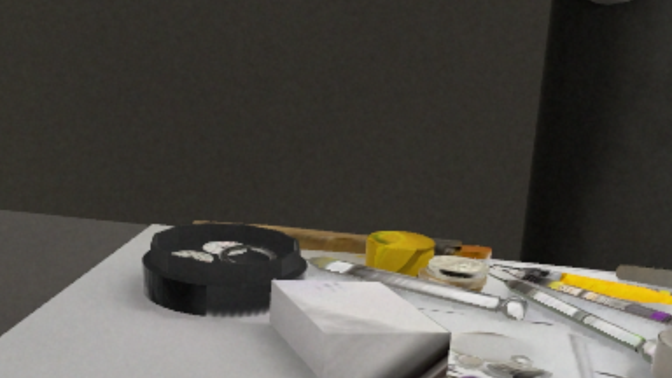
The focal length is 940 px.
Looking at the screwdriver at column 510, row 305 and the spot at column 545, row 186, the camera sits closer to the screwdriver at column 510, row 305.
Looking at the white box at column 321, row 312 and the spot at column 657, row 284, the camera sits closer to the white box at column 321, row 312.
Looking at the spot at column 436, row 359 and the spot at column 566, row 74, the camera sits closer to the spot at column 436, row 359.
